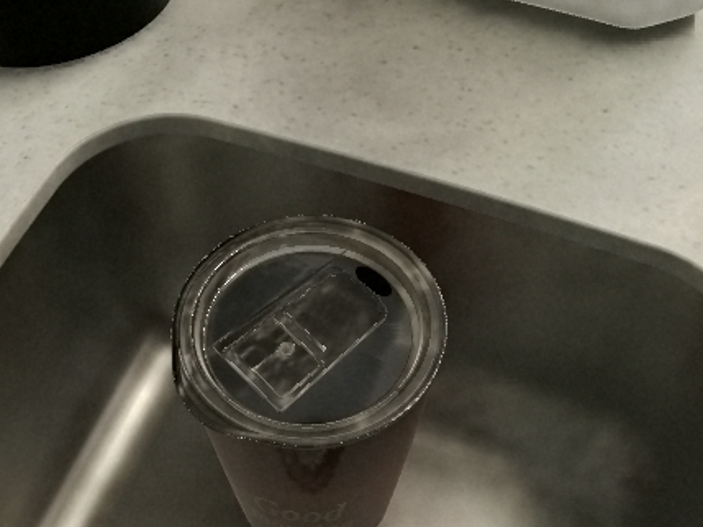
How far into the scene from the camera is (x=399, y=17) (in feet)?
1.212

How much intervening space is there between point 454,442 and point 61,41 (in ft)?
0.847

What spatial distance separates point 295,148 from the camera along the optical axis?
322mm

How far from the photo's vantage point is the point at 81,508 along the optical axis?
0.377 metres

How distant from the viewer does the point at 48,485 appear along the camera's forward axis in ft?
1.215

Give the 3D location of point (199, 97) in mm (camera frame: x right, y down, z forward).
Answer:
(-61, -67, 335)

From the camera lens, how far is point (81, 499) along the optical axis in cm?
37.9

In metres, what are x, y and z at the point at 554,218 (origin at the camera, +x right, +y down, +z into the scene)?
(0.073, -0.016, 0.301)

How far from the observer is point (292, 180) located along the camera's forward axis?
0.342 meters

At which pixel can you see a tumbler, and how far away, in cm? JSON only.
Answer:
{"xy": [353, 501], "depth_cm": 30.5}

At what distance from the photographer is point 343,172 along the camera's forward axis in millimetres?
323

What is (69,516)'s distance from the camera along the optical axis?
373 mm
